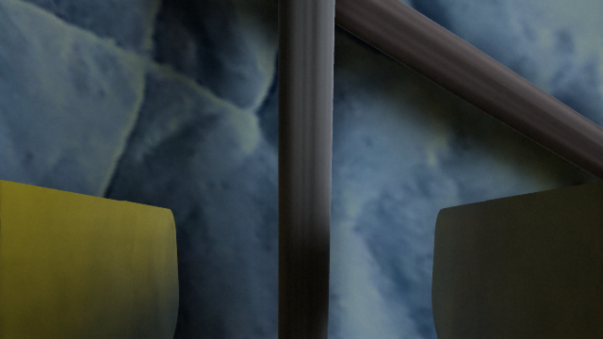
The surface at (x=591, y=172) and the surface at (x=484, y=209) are 3.3 cm apart.
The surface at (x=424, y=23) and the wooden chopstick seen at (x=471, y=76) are 0.9 cm apart.
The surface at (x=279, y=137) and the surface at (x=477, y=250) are 2.9 cm apart.
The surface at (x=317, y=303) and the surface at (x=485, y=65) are 3.8 cm apart.
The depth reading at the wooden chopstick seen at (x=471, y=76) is 9.1 cm.
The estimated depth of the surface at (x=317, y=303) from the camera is 9.4 cm.
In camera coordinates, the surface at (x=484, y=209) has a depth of 7.0 cm.
